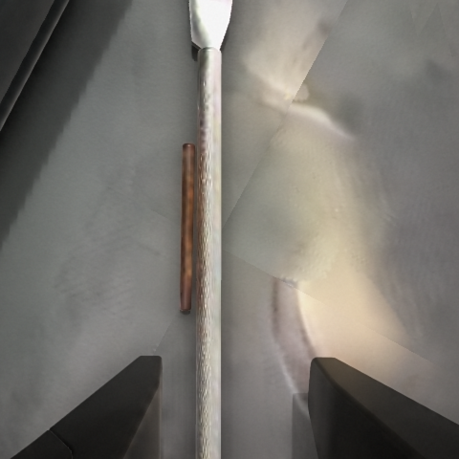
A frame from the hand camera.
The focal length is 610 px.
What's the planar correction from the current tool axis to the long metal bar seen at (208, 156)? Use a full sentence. The lateral and vertical move bringing the gripper in line with the long metal bar seen at (208, 156) is 0.4 cm left and 3.9 cm up.
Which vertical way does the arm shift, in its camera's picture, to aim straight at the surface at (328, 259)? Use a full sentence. Judging by the wrist camera, the tool tip reaches alignment with the surface at (328, 259) by moving up.
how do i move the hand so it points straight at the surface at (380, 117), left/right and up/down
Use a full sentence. In the wrist camera view, aligning the jaws with the surface at (380, 117) takes a move of 3.1 cm right and 4.6 cm up.
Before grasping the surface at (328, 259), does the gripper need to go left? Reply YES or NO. NO.
